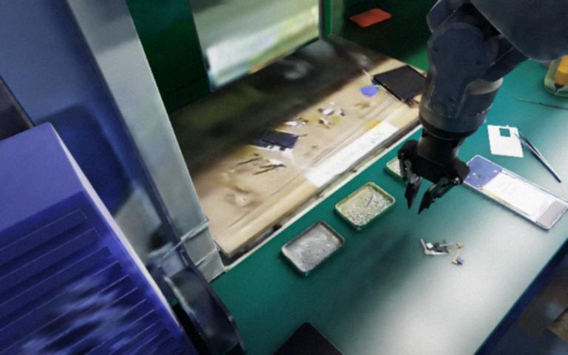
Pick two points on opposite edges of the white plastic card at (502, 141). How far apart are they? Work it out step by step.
Actual span ≈ 5.6 cm
Opposite edges: (489, 141), (519, 141)
Span in the image = 519 − 489 = 30 px
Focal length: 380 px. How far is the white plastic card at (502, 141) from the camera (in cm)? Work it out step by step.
Distance = focal length × actual span ÷ span in the image = 380 × 5.6 ÷ 30 = 70.9 cm
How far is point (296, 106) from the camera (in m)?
0.815
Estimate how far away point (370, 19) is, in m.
1.163
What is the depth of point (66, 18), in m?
0.292
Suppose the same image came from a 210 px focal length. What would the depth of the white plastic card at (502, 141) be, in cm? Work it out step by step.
Distance = focal length × actual span ÷ span in the image = 210 × 5.6 ÷ 30 = 39.2 cm
